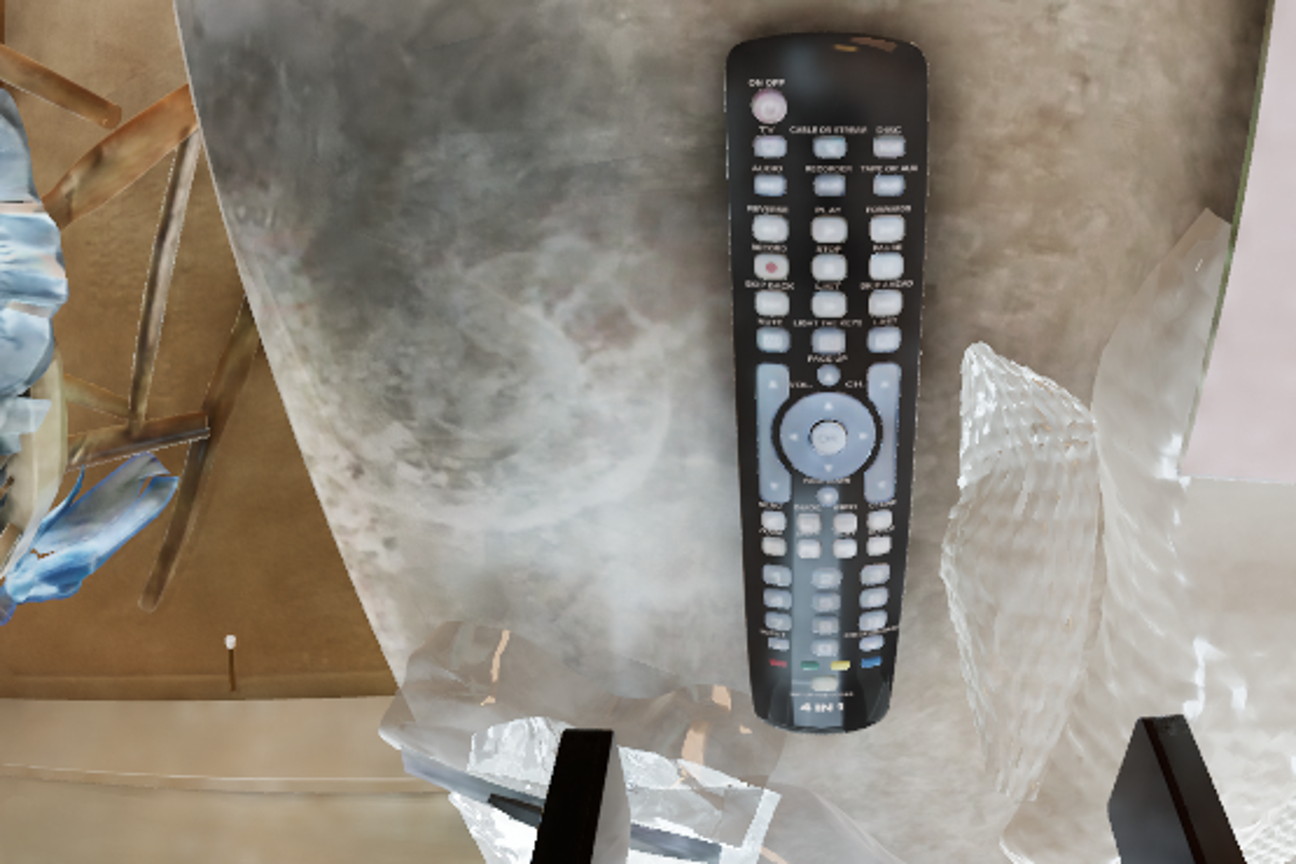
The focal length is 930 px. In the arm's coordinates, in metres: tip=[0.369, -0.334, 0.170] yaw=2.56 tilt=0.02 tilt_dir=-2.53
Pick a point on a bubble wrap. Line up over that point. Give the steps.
Bubble wrap: pixel (1040, 503)
Going straight down, the gripper lands at: (825, 376)
Offset right in the picture ≈ 0.062 m
Offset up in the picture ≈ -0.037 m
Picture right, in the arm's axes = (cos(yaw), sin(yaw)) = (cos(2.56), sin(2.56)) = (-0.836, 0.549)
Picture up, in the arm's axes = (-sin(yaw), cos(yaw)) = (-0.549, -0.836)
Move = offset right × picture right + offset up × picture up = 0.062 × (-0.836, 0.549) + (-0.037) × (-0.549, -0.836) = (-0.032, 0.065) m
New position = tip + move = (0.369, -0.334) + (-0.032, 0.065) = (0.337, -0.269) m
Distance to move = √((-0.032)² + 0.065²) = 0.072 m
Lined up before moving (within 0.02 m)? 0.072 ≥ 0.02, so no
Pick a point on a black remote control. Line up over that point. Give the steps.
Black remote control: pixel (832, 157)
Going straight down, the gripper lands at: (825, 376)
Offset right in the picture ≈ 0.001 m
Offset up in the picture ≈ 0.055 m
Picture right, in the arm's axes = (cos(yaw), sin(yaw)) = (cos(2.56), sin(2.56)) = (-0.836, 0.549)
Picture up, in the arm's axes = (-sin(yaw), cos(yaw)) = (-0.549, -0.836)
Move = offset right × picture right + offset up × picture up = 0.001 × (-0.836, 0.549) + 0.055 × (-0.549, -0.836) = (-0.031, -0.045) m
New position = tip + move = (0.369, -0.334) + (-0.031, -0.045) = (0.338, -0.379) m
Distance to move = √((-0.031)² + (-0.045)²) = 0.055 m
Lined up before moving (within 0.02 m)? 0.055 ≥ 0.02, so no
